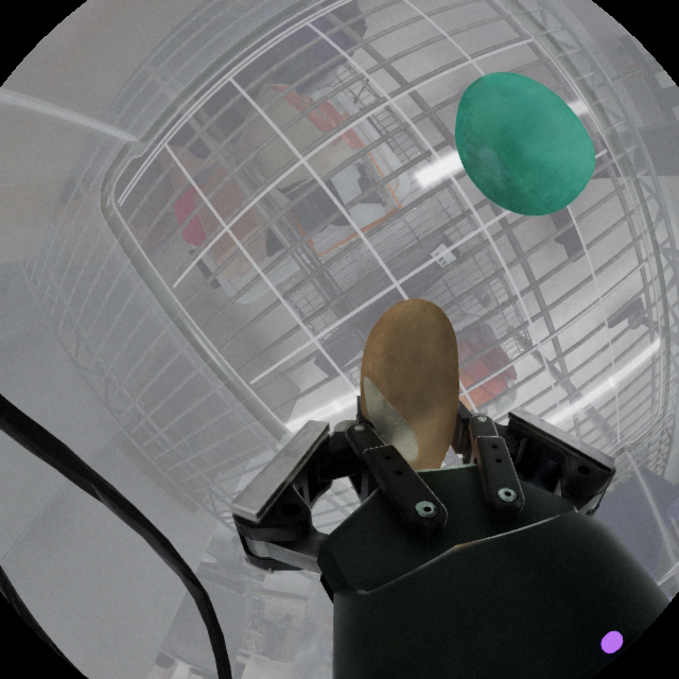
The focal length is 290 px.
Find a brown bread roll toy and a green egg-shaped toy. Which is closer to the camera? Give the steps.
Brown bread roll toy: at (403, 340), depth ≈ 12.2 cm
Green egg-shaped toy: at (520, 145), depth ≈ 7.2 cm
Compare the depths: 7.2 < 12.2
Answer: green egg-shaped toy
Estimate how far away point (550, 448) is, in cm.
9.2
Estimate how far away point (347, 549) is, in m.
0.062
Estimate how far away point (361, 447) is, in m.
0.107
